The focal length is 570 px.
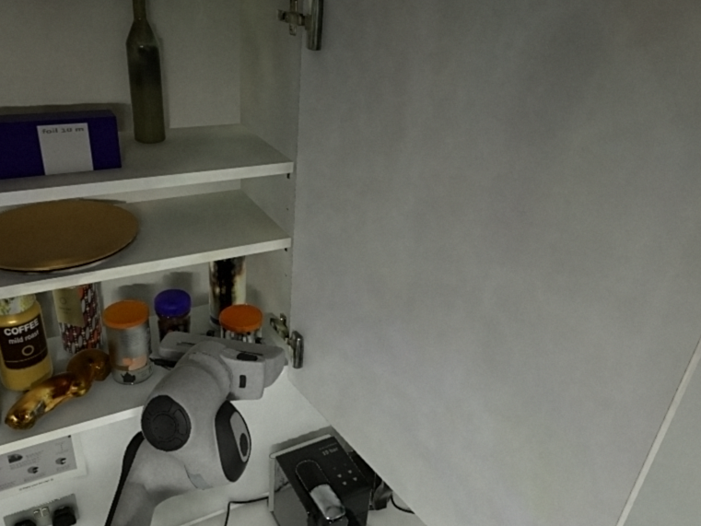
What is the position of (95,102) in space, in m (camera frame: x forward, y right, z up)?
(0.949, -0.432, 0.271)

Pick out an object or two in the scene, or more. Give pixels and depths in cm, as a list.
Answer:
- plate (79, 235): 90.0 cm
- white cupboard door (535, 159): 55.2 cm
- patterned tin (73, 321): 102.2 cm
- black coffee machine (318, 503): 132.6 cm
- blue flat box (64, 136): 77.3 cm

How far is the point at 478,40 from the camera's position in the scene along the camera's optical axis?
57.1 centimetres

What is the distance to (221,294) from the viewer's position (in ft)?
3.680

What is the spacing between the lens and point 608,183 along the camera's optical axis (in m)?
0.502

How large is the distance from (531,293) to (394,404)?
31.8cm

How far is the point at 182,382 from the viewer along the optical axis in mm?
740

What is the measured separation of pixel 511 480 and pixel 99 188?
2.136 ft

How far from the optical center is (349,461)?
1460 mm

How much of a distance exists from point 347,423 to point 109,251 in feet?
1.530

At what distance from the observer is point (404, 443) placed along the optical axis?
0.833 metres

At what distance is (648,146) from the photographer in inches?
18.43

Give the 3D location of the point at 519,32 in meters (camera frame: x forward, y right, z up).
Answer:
(0.534, 0.156, 0.213)

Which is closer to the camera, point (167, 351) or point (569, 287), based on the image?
point (569, 287)

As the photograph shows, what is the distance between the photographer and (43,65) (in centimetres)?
88.6

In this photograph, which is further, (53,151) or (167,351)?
(167,351)

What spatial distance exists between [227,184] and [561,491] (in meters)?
0.809

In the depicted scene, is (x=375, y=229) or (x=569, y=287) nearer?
(x=569, y=287)
